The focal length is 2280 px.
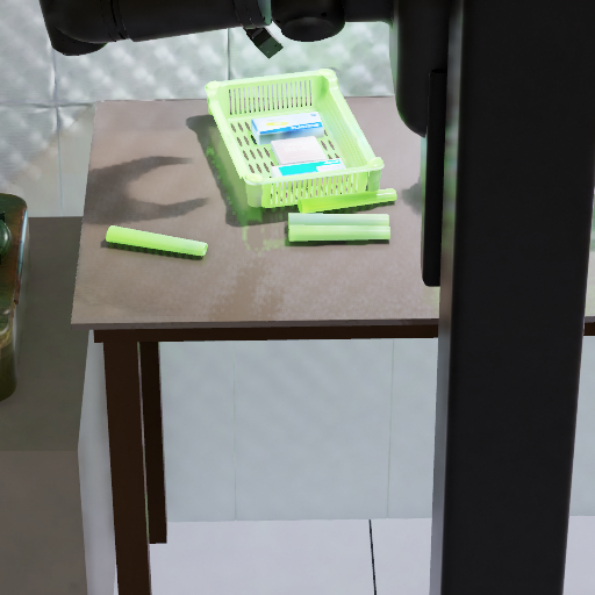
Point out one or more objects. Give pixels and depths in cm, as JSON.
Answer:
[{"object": "pale pink square box", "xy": [292, 153], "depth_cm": 326.6}, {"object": "green basket", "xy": [343, 141], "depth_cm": 330.2}, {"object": "green tube", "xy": [331, 201], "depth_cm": 315.6}]

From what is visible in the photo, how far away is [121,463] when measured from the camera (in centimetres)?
311.3

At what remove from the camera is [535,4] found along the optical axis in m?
2.31

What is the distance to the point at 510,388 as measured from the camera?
101.34 inches

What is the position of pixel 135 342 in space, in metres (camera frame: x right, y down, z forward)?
(-0.213, 0.059, 3.003)

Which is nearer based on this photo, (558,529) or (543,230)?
(543,230)

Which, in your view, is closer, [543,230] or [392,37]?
[543,230]

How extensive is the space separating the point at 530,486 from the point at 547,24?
23.46 inches

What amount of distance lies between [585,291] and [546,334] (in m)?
0.07

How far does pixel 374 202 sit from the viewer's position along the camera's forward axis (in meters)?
3.17

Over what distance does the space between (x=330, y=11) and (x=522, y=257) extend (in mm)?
372

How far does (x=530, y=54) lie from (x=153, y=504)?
5.398ft

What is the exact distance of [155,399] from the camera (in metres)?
3.68

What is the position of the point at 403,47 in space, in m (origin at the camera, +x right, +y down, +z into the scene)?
(0.119, -0.281, 2.558)

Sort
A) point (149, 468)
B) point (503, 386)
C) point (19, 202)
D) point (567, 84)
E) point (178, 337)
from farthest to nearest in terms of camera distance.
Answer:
1. point (149, 468)
2. point (19, 202)
3. point (178, 337)
4. point (503, 386)
5. point (567, 84)

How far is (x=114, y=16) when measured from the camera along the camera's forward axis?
2679mm

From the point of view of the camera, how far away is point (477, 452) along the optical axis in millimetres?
2623

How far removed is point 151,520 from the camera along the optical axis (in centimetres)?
381.6
